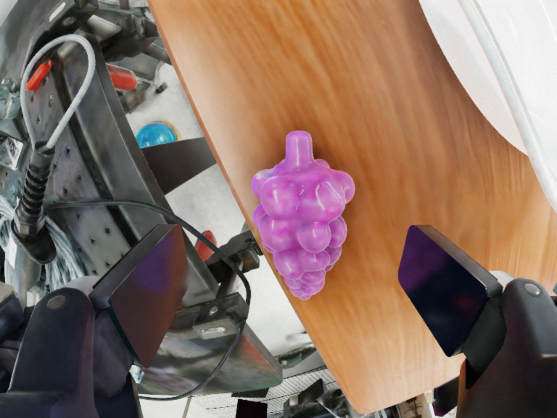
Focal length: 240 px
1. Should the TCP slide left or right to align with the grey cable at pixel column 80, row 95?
Left
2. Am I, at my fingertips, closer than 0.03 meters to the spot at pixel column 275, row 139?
No
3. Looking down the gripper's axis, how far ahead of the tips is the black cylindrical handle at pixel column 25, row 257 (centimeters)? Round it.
3 centimeters
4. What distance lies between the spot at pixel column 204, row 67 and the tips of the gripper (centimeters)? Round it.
9 centimeters
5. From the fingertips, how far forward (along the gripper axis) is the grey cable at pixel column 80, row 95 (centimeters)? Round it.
6 centimeters
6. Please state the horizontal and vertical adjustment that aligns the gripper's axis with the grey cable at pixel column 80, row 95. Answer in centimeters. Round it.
Left: 14 centimeters / up: 7 centimeters
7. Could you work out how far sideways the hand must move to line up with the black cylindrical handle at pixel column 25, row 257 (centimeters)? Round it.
Left: 23 centimeters
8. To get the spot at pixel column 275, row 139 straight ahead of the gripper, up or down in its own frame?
Up
